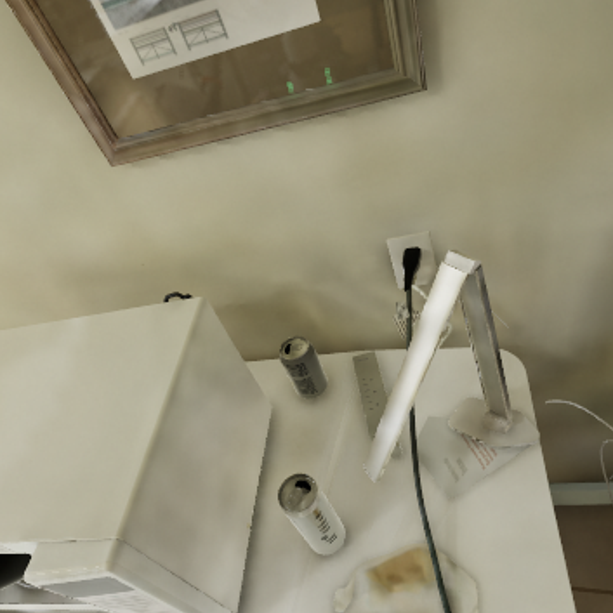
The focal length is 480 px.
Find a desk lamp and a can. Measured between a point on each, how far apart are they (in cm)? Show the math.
Desk lamp: pixel (450, 282), depth: about 51.6 cm
Can: pixel (303, 374), depth: about 85.7 cm
Offset across the image: about 21.8 cm
Depth offset = 85.7 - 51.6 = 34.1 cm
Distance = sqrt(offset across the image^2 + depth offset^2) = sqrt(21.8^2 + 34.1^2) = 40.5 cm
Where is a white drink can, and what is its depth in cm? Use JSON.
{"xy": [320, 537], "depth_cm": 66.0}
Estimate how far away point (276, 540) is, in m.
0.746
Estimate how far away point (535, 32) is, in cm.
55.2
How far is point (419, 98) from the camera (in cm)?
61.7
